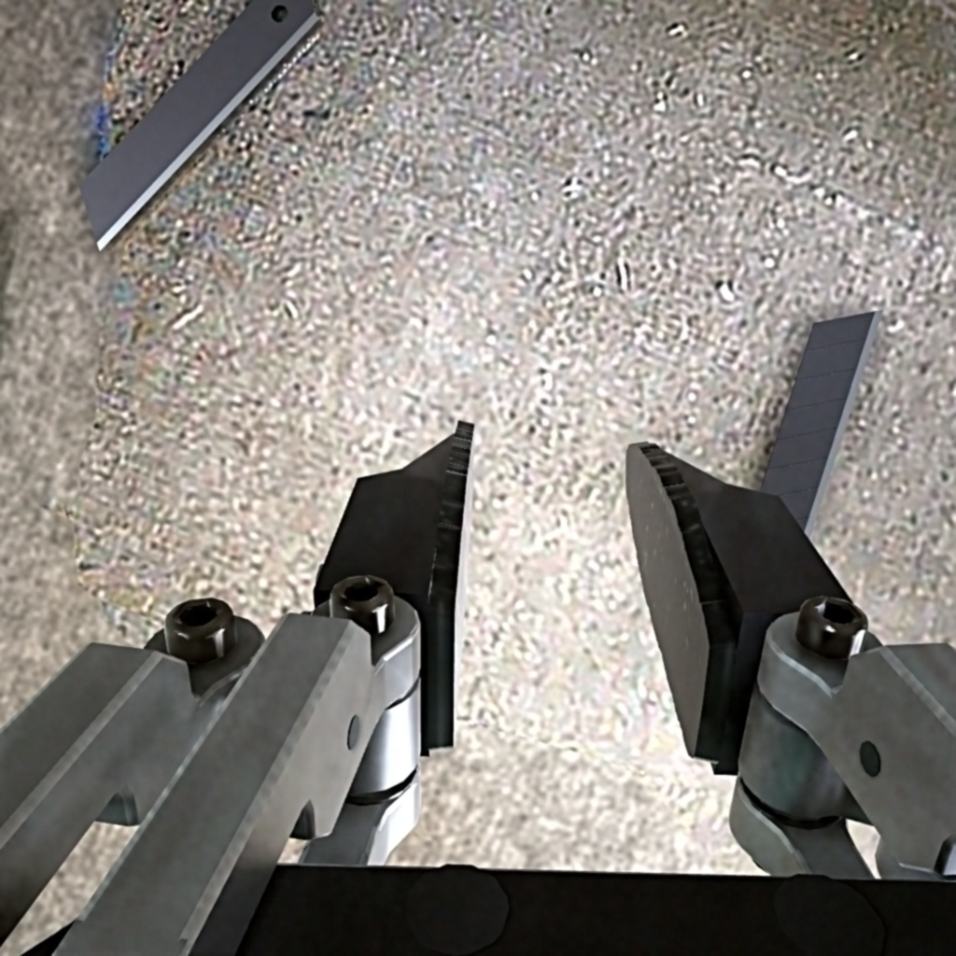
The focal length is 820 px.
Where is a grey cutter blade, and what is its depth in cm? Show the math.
Position in the image: (806, 484)
Endpoints: (787, 405), (846, 424)
Size in pixels = √((846 − 787)² + (424 − 405)²) = 62 px
Actual size ≈ 1.8 cm
Distance from the camera = focal length × actual size / size in pixels = 820 × 1.8 / 62 = 23.8 cm
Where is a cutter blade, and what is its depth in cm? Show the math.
Position in the image: (106, 202)
Endpoints: (168, 89), (212, 131)
Size in pixels = √((212 − 168)² + (131 − 89)²) = 61 px
Actual size ≈ 1.8 cm
Distance from the camera = focal length × actual size / size in pixels = 820 × 1.8 / 61 = 24.2 cm
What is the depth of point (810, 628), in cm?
6.9
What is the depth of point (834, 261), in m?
0.24
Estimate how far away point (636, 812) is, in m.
0.24
